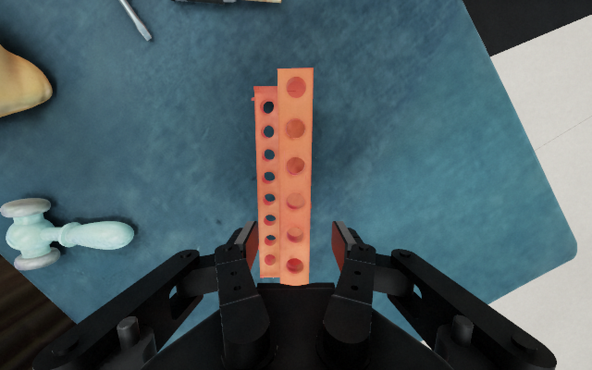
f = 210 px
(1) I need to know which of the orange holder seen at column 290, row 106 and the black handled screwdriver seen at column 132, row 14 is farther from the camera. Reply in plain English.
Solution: The black handled screwdriver.
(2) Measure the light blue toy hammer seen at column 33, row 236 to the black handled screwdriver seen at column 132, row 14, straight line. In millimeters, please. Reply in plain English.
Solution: It comes to 255 mm.
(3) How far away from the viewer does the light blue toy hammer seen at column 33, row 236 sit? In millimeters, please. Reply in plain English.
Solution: About 232 mm from the camera.
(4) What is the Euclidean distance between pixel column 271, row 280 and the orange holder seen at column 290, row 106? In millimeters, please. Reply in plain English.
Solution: Roughly 226 mm in a straight line.
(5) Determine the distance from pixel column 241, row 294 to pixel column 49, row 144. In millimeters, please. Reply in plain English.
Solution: Straight line: 319 mm.
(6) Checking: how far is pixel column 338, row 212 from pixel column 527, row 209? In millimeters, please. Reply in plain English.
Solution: It comes to 229 mm.
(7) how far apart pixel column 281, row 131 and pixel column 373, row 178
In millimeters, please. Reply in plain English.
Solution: They're about 151 mm apart.
